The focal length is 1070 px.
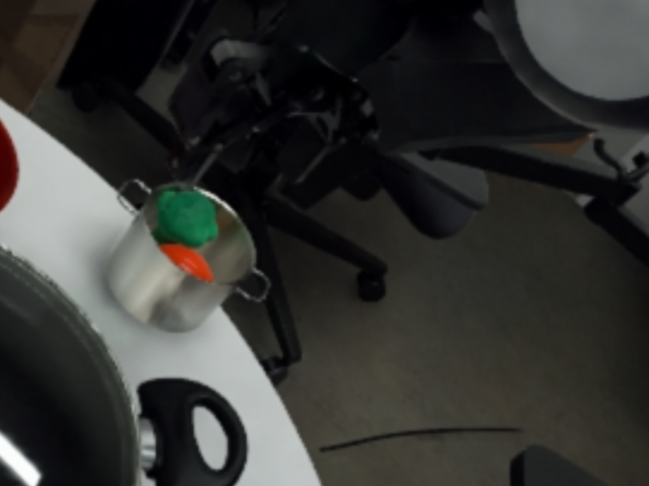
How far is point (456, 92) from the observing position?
447 mm

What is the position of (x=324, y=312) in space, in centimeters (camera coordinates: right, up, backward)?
(0.0, -13.6, -209.6)

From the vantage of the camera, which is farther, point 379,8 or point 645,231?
point 645,231

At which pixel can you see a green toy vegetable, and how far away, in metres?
(190, 226), 0.775 metres

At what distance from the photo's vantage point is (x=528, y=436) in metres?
2.23

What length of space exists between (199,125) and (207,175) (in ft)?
4.82

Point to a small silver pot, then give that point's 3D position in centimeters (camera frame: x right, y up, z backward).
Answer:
(176,290), at (-10.5, -3.4, -76.0)

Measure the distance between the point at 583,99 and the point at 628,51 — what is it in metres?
0.02

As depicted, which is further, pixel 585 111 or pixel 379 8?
pixel 379 8

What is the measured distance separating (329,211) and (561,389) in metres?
0.67

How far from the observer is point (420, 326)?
7.399ft

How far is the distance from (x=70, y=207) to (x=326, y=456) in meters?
1.11

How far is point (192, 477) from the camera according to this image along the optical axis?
58.1 centimetres

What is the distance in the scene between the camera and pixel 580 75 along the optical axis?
34.5 centimetres

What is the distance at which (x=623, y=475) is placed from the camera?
234.8cm

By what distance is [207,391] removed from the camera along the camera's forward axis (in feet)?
2.04

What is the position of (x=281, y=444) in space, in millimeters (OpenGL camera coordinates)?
(-32, -149, -790)

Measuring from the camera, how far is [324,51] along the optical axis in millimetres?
498

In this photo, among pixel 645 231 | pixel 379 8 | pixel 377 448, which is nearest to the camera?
pixel 379 8
